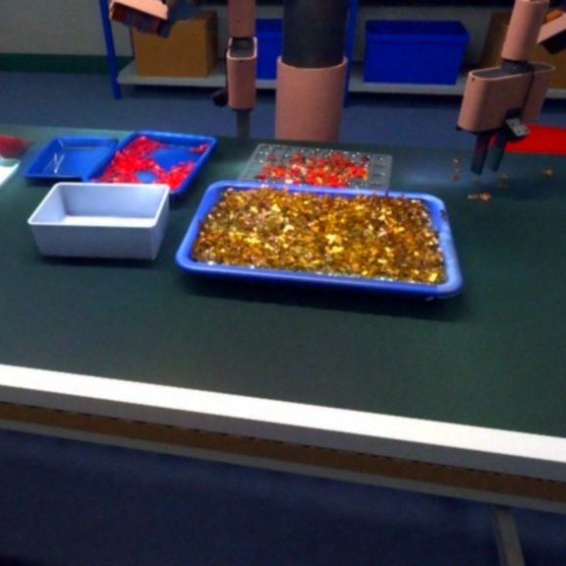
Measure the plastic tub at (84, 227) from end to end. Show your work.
Actual size ≈ 20.3 cm
Endpoints: (30, 218), (168, 222)
Apparent size = √((168 - 30)² + (222 - 218)²) = 138 px
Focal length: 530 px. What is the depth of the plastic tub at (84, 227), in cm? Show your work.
Depth = focal length · actual size / apparent size = 530 · 20.3 / 138 = 78.0 cm
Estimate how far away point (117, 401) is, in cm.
54.6
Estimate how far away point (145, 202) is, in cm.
87.1
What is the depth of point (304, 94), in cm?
133.0
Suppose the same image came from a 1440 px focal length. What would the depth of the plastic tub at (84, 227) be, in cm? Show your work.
Depth = focal length · actual size / apparent size = 1440 · 20.3 / 138 = 211.8 cm
